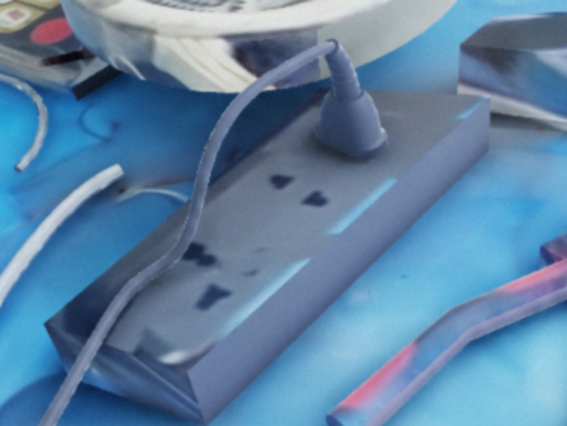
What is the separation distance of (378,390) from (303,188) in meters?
0.078

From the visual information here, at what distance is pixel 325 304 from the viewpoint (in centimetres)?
26.7

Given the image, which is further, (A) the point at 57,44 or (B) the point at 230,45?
(A) the point at 57,44

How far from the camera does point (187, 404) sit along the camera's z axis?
9.38 inches

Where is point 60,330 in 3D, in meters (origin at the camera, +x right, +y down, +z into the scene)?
(-0.067, 0.036, 0.244)

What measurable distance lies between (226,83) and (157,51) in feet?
0.097

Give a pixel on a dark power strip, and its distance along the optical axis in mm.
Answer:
[254, 238], 259 mm

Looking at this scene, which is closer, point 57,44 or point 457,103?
point 457,103

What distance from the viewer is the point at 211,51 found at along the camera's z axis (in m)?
0.302

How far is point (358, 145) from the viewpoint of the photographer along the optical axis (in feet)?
0.911

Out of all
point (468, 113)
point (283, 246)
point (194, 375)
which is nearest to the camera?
point (194, 375)

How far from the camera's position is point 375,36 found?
12.12 inches

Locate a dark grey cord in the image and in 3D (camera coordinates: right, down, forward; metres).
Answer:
(202, 176), at (-0.024, -0.011, 0.238)

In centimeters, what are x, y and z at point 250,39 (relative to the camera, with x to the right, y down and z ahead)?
(-1.2, -6.5, 29.7)

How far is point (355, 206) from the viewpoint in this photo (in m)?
0.264

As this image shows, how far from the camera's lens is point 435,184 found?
0.293m

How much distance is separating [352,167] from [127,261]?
8.4cm

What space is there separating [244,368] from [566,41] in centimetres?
18.3

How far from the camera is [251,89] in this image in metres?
0.237
